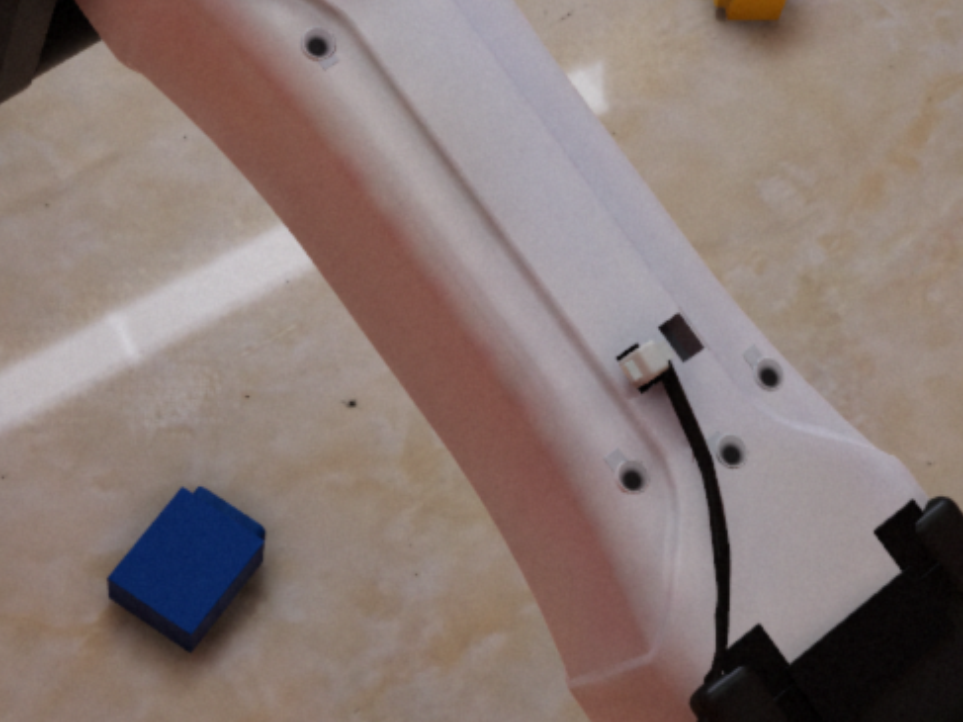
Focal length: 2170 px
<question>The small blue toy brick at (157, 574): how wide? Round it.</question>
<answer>approximately 5 centimeters</answer>
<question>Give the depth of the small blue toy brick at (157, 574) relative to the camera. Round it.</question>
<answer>approximately 66 centimeters</answer>
